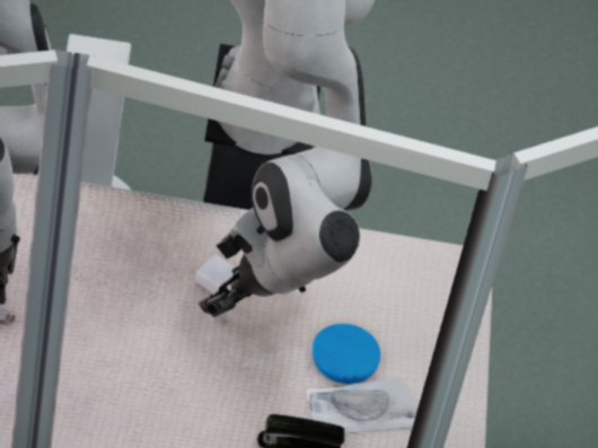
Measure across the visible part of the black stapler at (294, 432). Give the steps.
Actual span ≈ 12.0 cm
Opposite edges: (264, 431), (345, 436)
Apparent span = √((345 − 264)² + (436 − 431)²) = 81 px
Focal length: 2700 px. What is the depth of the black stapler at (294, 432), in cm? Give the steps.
Depth = focal length × actual span ÷ apparent span = 2700 × 12.0 ÷ 81 = 400.0 cm
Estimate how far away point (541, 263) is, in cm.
518.1
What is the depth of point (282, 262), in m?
3.807
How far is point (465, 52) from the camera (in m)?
5.488
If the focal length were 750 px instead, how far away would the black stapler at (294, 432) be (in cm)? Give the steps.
Depth = focal length × actual span ÷ apparent span = 750 × 12.0 ÷ 81 = 111.1 cm
